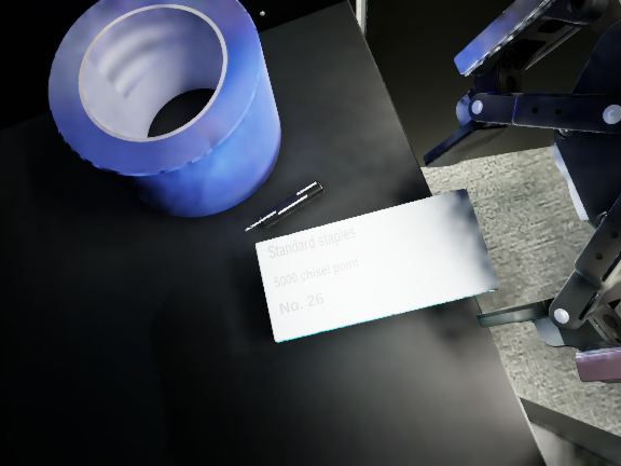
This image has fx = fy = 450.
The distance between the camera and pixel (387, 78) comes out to 414 mm.
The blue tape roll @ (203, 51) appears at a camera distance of 260 mm.
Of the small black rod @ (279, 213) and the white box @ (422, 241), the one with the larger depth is the small black rod.
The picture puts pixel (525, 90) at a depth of 477 mm.
